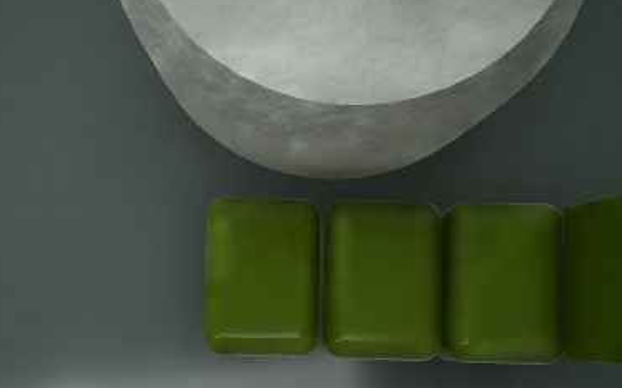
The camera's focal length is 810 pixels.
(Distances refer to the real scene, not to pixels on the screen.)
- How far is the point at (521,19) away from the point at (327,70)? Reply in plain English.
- distance from the point at (521,19) to the point at (327,70) is roughly 3.4cm
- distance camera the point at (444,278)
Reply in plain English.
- The distance between the lens and the point at (444,278) is 17.6cm.
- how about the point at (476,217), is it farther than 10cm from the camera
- yes
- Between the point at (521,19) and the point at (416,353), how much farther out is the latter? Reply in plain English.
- The range offset of the point at (416,353) beyond the point at (521,19) is 2.4cm.
